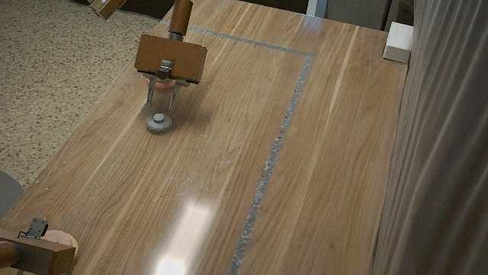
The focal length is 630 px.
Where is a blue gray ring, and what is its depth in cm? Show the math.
Position in the image: (161, 124)
Opposite edges: (145, 123), (171, 123)
Span in pixels = 171 − 145 = 26 px
Actual span ≈ 6.1 cm
Distance from the camera = focal length × actual span / span in pixels = 630 × 6.1 / 26 = 147.8 cm
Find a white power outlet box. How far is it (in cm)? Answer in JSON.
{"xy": [397, 51], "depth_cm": 179.1}
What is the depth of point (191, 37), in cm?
184.2
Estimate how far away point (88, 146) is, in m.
1.462
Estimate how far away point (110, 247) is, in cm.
124.6
